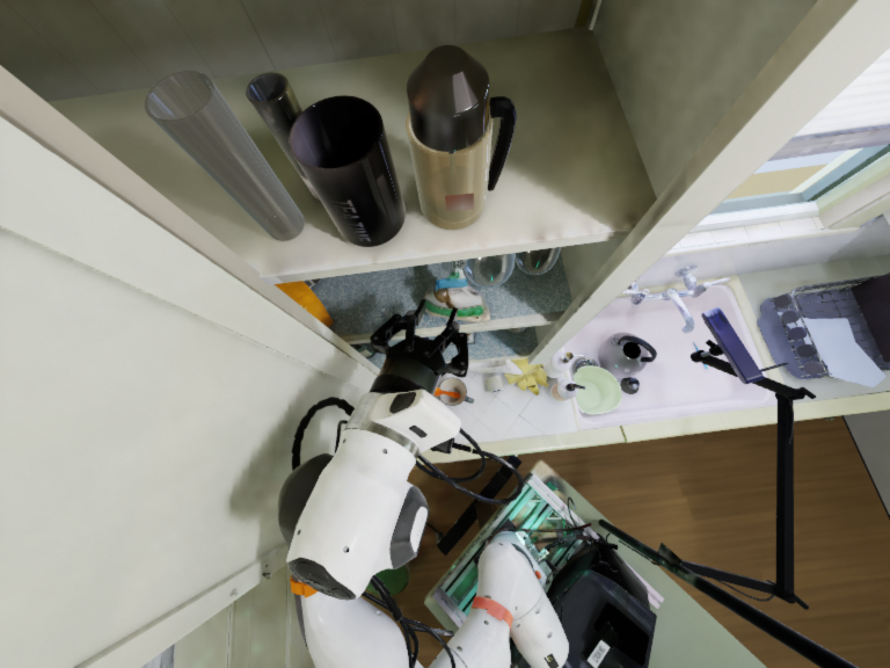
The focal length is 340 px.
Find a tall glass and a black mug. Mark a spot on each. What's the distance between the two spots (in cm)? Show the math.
Tall glass: at (185, 106), depth ≈ 25.6 cm
Black mug: at (364, 162), depth ≈ 26.0 cm
Offset in the image plane ≈ 14.1 cm
Depth offset = 26.0 - 25.6 = 0.4 cm
Distance = sqrt(offset in the image plane^2 + depth offset^2) = sqrt(14.1^2 + 0.4^2) = 14.1 cm
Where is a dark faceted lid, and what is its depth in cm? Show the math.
Pixel: (447, 106)
Edges: (407, 99), (488, 99)
Span in pixels = 488 - 407 = 81 px
True span ≈ 5.9 cm
Depth = focal length * true span / span in pixels = 340 * 5.9 / 81 = 24.8 cm
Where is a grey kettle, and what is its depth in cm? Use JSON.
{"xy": [618, 348], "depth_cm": 133.6}
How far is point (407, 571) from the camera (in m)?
1.701
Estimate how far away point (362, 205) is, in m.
0.297
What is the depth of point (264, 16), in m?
0.399
